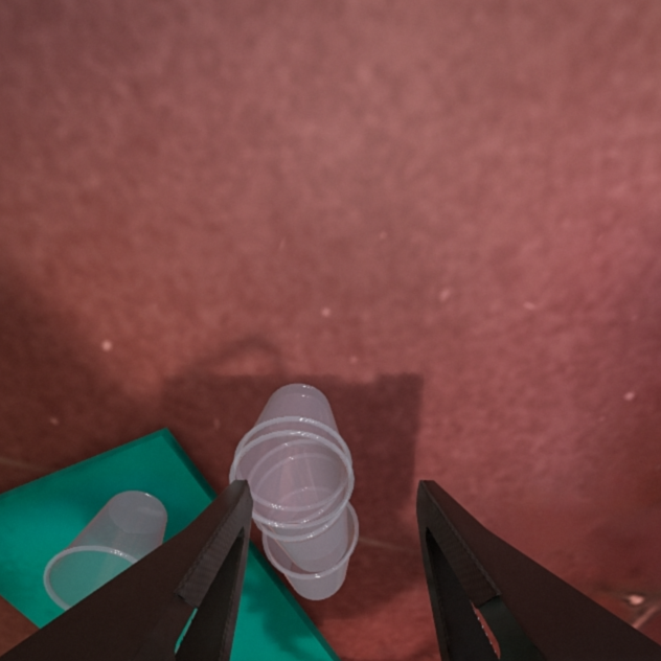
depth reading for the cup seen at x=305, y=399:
15.9 cm
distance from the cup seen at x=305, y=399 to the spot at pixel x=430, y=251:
7.2 cm
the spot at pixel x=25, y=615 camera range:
21.8 cm
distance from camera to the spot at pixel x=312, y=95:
13.5 cm
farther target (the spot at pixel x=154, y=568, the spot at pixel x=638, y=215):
The spot at pixel x=638, y=215
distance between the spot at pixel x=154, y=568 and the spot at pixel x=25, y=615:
20.6 cm
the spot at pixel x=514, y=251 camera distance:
15.5 cm
